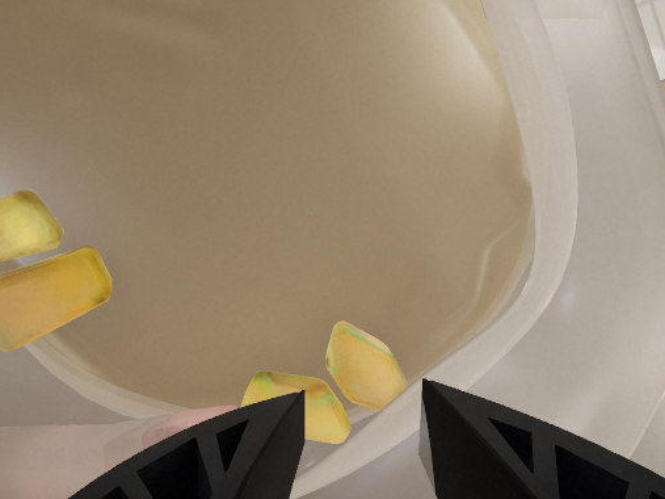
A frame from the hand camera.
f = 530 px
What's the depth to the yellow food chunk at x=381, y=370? 0.127 metres
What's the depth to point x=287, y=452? 0.085 metres
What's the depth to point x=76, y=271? 0.112 metres
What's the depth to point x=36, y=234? 0.111 metres
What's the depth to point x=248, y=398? 0.127 metres
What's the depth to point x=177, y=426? 0.126 metres
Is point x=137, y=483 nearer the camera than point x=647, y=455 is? yep
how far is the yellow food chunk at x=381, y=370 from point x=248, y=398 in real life 0.033 metres
